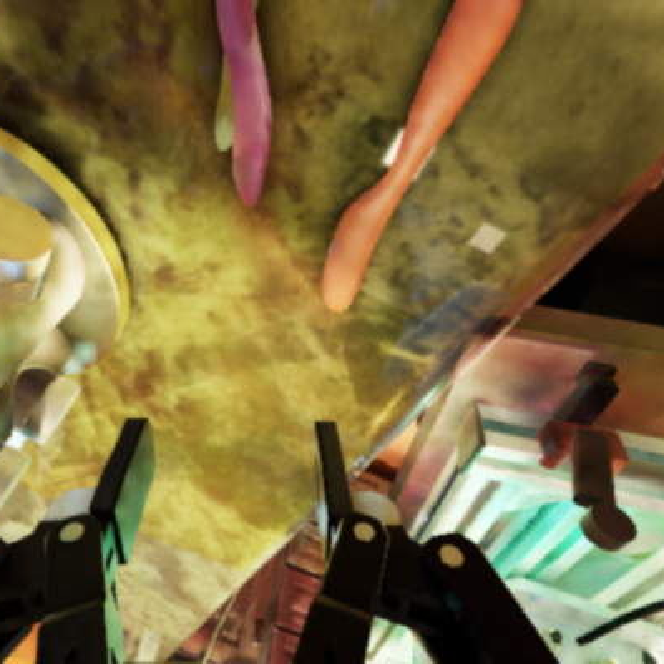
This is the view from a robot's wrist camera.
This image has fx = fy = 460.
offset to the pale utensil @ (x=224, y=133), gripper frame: left: 0.4 in, up: 3.2 in and forward: 5.1 in
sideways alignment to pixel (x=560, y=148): right: 5.6 in
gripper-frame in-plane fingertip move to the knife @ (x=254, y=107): right: 0.2 in and up: 3.6 in
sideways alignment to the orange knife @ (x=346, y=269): right: 2.2 in
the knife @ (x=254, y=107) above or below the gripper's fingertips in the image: above
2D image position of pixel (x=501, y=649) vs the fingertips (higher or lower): lower
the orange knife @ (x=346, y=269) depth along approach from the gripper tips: 4.9 in
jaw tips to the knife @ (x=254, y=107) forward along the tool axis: 4.7 in
